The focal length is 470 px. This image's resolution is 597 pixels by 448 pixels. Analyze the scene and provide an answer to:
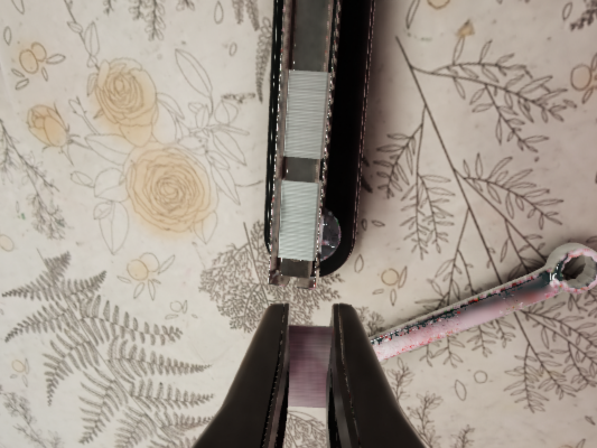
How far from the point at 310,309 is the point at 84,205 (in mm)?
112

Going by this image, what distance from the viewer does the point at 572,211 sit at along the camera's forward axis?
0.177m

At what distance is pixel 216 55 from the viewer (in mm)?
178

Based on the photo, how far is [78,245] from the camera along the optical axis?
0.720 feet

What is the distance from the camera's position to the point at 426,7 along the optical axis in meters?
0.161

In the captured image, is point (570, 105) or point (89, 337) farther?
point (89, 337)

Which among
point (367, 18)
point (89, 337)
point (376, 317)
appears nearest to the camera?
point (367, 18)

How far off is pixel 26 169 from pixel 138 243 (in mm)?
59

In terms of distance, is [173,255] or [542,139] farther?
[173,255]

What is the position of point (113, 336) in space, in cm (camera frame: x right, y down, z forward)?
(-9.3, 5.6, 23.6)

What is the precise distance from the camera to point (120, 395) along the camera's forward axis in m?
0.250

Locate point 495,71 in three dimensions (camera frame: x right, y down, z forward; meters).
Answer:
(0.069, -0.053, 0.164)

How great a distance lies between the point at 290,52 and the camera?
0.490 feet

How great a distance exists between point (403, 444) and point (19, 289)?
22.8 centimetres

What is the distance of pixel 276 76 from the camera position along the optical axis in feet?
0.553

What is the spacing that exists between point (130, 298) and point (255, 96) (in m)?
0.115

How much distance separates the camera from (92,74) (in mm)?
189
